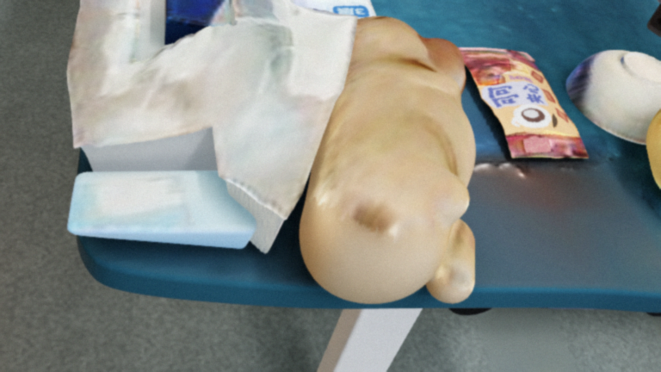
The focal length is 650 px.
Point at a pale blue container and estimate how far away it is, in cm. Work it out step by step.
Position in the image: (188, 207)
Edge pixels: (71, 197), (248, 211)
Span in pixels = √((248 - 71)² + (211 - 197)²) = 178 px
Real span ≈ 10.4 cm
Distance from the camera = focal length × real span / span in pixels = 650 × 10.4 / 178 = 38.0 cm
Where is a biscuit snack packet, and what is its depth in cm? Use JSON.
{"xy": [513, 99], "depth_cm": 60.2}
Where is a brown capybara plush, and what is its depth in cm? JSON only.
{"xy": [408, 228], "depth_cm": 36.6}
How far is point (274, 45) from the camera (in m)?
0.455
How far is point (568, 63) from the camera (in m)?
0.708
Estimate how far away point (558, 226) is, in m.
0.520
